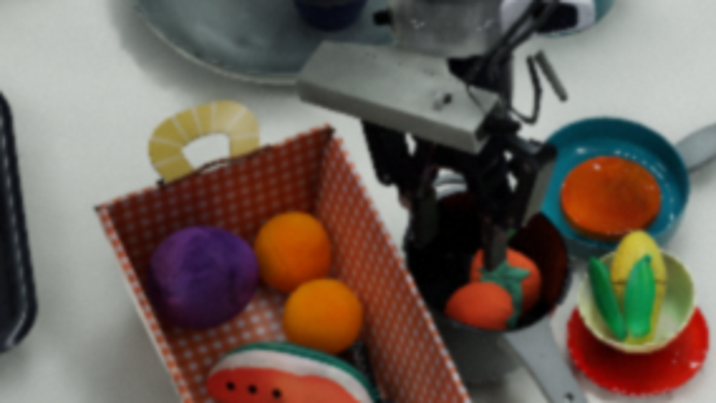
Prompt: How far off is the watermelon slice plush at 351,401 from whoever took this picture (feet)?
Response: roughly 9 ft

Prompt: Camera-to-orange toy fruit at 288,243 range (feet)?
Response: roughly 9 ft

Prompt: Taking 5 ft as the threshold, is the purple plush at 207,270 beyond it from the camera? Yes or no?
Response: yes

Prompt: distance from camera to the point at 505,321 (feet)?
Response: roughly 9 ft

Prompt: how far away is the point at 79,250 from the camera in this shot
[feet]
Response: roughly 10 ft

